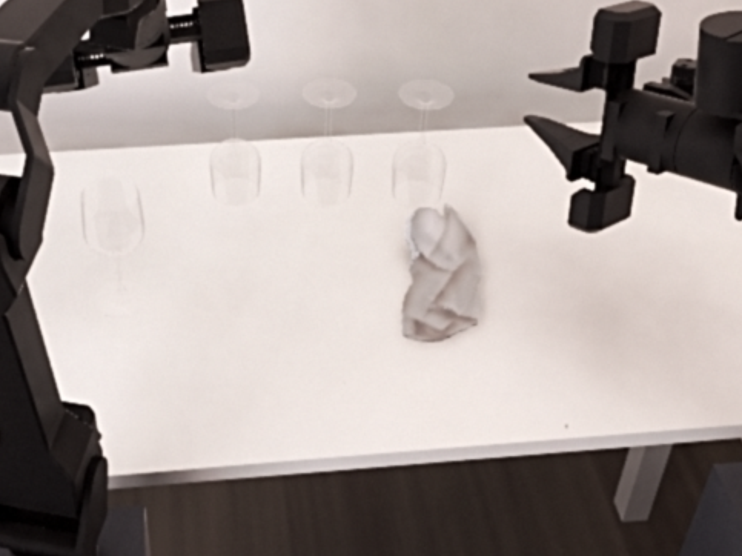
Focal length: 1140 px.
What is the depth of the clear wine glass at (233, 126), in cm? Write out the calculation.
True size ≈ 13.7 cm
Edges: (233, 80), (235, 205)
Size in pixels = √((235 − 233)² + (205 − 80)²) = 125 px
Distance = focal length × true size / size in pixels = 1140 × 13.7 / 125 = 124.9 cm
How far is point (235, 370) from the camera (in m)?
1.052
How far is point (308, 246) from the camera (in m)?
1.188
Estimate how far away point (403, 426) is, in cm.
99.6
